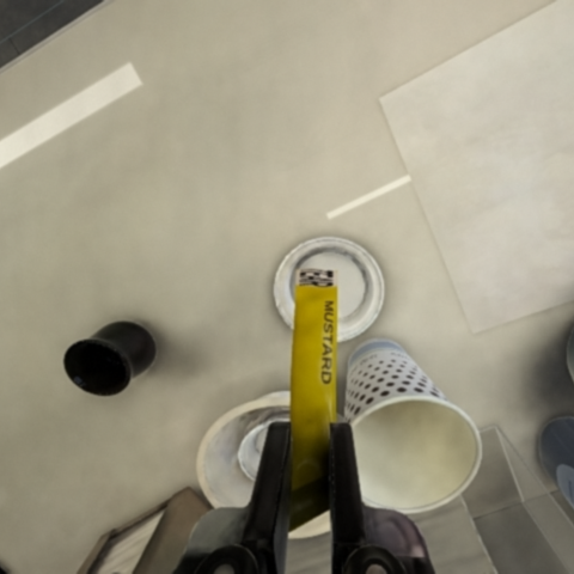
Break down the path from the hand to the white rectangular sheet seen at <556, 158> into its three gripper-frame parts.
right 19.4 cm, up 11.6 cm, forward 18.0 cm
